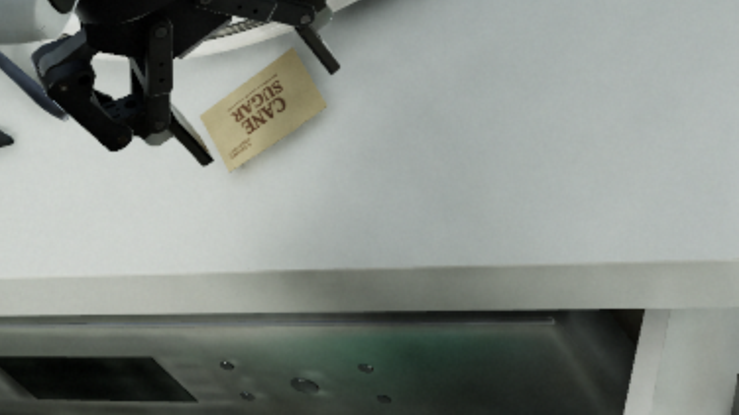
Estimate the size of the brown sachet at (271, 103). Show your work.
Physical size ≈ 6.0 cm
Edge pixels: (214, 145), (310, 76)
Apparent size = sqrt((310 - 214)^2 + (145 - 76)^2) = 118 px
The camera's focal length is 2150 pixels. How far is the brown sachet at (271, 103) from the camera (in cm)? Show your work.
Depth = focal length * physical size / apparent size = 2150 * 6.0 / 118 = 109.3 cm
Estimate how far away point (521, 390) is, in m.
1.068
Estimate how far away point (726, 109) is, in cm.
95.0
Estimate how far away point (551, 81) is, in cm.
101.2
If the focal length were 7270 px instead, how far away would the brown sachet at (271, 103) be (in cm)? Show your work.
Depth = focal length * physical size / apparent size = 7270 * 6.0 / 118 = 369.7 cm
